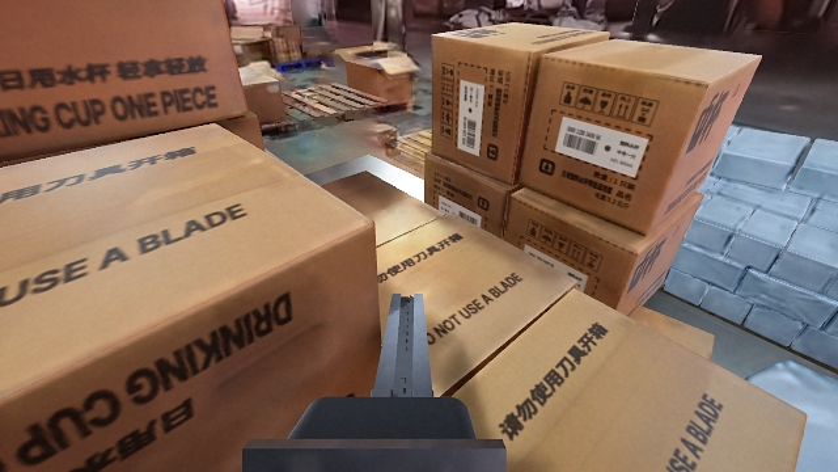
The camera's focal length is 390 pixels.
vertical end effector jog to point (663, 47) in wrist frame	Up: 10.7 cm
vertical end effector jog to point (665, 382) in wrist frame	Down: 6.4 cm
finger-to-point (555, 244) gap	24.3 cm
